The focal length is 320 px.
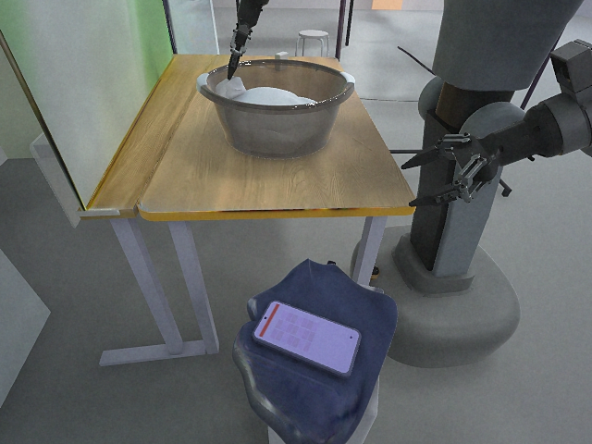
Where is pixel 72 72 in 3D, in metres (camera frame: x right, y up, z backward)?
(-0.437, 0.292, -0.632)

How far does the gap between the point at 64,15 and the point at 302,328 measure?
73.2 cm

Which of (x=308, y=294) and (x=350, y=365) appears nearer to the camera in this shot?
(x=350, y=365)

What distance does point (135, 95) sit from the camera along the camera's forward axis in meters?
0.991

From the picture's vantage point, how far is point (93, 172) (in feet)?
2.268

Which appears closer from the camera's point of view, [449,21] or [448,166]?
[449,21]

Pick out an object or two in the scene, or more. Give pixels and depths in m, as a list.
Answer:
- purple smartphone [331,349]: 0.486 m
- translucent plastic basin [242,132]: 0.763 m

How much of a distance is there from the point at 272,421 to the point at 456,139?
47.4 cm

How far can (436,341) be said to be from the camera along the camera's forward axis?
100.4 cm

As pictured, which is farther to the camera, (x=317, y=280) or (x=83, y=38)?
(x=83, y=38)

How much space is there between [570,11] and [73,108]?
0.937 m

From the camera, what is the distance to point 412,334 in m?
1.015

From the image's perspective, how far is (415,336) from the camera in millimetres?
1012

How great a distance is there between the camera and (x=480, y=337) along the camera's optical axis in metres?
1.013

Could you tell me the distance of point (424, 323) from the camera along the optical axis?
1019 millimetres

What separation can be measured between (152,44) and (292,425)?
1315 millimetres

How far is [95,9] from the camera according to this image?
2.484ft

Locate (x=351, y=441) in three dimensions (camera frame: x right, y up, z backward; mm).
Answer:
(96, -375, -551)
